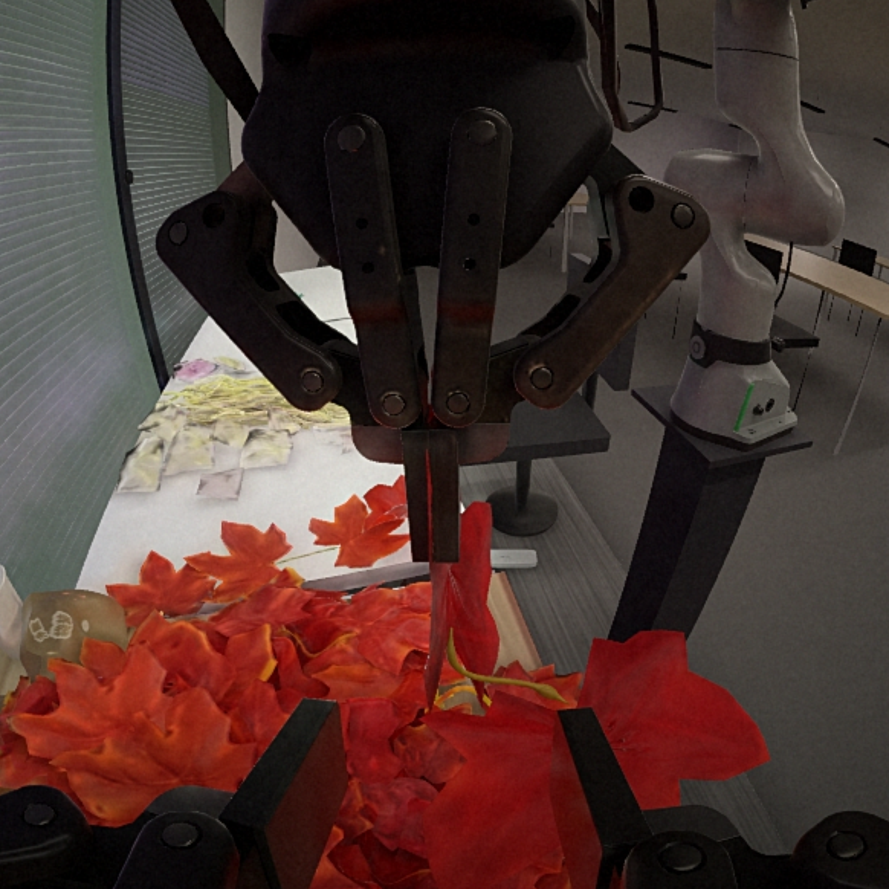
Which is closest to the pincers, the spot at <210, 686> or the spot at <517, 242>?
[A] the spot at <210, 686> [B] the spot at <517, 242>
Answer: B
Find: distance between gripper tips and the maple leaf at <408, 611>.
[A] 13.3 inches [B] 8.4 inches
Answer: A
The spot at <268, 326>, relative to the gripper: left side or right side?
[A] right [B] left
Answer: B
